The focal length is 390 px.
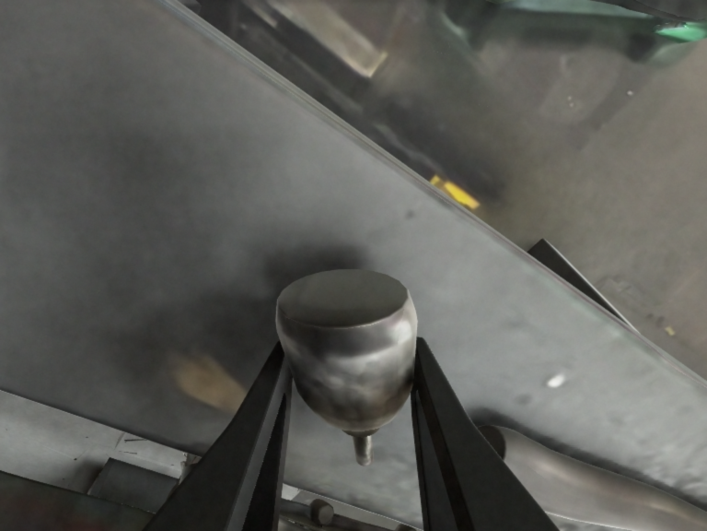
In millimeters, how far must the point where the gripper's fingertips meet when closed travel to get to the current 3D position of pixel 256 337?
50

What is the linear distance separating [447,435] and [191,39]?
116 mm

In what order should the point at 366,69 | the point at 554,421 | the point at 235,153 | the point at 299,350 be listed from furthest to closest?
the point at 366,69 → the point at 554,421 → the point at 235,153 → the point at 299,350

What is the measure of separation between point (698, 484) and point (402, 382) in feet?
0.78

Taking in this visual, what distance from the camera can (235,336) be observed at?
0.509ft

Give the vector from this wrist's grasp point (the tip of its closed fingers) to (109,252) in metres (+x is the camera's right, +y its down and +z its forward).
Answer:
(-0.083, -0.031, 0.010)

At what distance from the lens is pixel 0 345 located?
0.15m

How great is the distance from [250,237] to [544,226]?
2.255 feet

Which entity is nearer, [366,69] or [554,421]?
[554,421]

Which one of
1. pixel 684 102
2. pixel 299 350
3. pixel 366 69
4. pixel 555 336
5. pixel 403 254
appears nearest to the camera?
pixel 299 350

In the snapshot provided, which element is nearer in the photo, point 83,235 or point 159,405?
point 83,235

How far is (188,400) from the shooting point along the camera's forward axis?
0.17 meters

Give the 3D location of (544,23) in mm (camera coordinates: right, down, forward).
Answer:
(274, -347, 562)

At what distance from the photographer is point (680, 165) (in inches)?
27.22

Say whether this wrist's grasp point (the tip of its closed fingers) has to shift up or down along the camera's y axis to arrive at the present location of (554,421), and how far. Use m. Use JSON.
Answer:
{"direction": "down", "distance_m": 0.049}

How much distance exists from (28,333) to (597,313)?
0.732 feet

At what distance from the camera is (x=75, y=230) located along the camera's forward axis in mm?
130

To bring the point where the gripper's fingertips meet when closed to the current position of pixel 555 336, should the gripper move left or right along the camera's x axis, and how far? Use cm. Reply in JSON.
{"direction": "right", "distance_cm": 8.4}

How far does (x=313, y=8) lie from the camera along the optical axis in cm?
52.5

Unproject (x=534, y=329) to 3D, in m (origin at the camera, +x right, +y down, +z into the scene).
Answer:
(0.073, 0.026, 0.159)

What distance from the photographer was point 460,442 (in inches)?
3.22

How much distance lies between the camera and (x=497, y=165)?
640 mm

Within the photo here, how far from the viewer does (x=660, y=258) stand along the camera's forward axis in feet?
2.54

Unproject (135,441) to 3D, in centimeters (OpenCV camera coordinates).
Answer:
(-33.8, 27.2, 60.7)

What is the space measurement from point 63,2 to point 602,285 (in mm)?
890

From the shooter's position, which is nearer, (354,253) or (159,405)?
(354,253)

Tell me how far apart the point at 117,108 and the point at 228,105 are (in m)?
0.03
